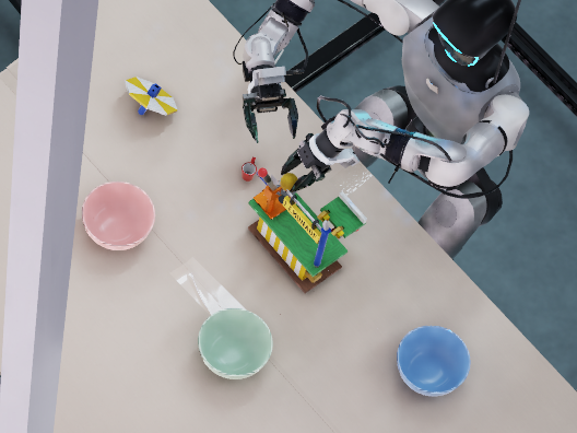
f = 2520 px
**Please report the distance between the lens and the pink bowl at (110, 208).**
4.55 m

**Depth to the parasol at (157, 95), please.**
4.65 m

**how far away is the pink bowl at (110, 208) from the blue bowl at (442, 352)**
0.65 m

**Estimate how far from the lens the blue bowl at (442, 352) is.**
4.50 m

**distance camera the spot at pixel (225, 65)**
4.73 m

